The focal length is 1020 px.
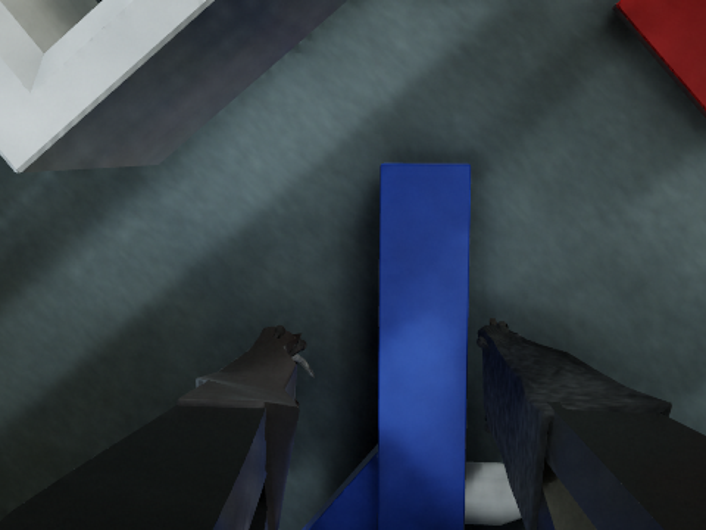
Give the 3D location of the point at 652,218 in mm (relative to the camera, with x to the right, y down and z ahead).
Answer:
(49, -8, 167)

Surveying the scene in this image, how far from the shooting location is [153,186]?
0.567ft

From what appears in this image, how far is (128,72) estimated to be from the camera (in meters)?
0.068

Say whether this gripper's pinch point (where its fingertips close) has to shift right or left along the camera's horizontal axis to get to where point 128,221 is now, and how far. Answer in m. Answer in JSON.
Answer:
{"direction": "left", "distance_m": 0.045}

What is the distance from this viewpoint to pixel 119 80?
6.8 centimetres

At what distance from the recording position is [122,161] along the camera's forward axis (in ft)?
0.297

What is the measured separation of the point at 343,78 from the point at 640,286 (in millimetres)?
60

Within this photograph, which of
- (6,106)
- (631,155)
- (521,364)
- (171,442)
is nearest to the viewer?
(6,106)

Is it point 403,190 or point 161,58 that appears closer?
point 161,58

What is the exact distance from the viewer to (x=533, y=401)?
0.133 meters

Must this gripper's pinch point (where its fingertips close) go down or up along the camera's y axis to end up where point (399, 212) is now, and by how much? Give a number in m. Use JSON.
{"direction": "up", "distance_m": 0.023}

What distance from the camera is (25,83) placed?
2.71 inches

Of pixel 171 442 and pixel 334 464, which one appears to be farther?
pixel 334 464

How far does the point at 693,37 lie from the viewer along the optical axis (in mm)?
159

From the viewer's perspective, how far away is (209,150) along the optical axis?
0.172 m

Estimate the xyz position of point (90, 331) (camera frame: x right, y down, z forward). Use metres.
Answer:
(-0.046, 0.012, 0.177)

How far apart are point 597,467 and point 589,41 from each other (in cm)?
7.8

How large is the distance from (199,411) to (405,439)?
0.045 m

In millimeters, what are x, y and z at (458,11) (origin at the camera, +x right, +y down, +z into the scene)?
(17, -41, 166)

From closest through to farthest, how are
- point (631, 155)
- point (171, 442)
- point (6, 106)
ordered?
point (6, 106) → point (171, 442) → point (631, 155)

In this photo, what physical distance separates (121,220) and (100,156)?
0.093 meters

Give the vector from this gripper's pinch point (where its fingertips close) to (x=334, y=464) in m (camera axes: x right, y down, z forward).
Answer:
(-0.009, 0.020, 0.013)

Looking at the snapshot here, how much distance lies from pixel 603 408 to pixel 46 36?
0.272ft

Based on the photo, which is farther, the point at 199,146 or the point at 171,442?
the point at 199,146

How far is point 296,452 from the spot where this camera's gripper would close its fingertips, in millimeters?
28

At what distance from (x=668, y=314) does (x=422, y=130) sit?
5.1cm

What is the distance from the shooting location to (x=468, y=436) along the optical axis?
174 mm
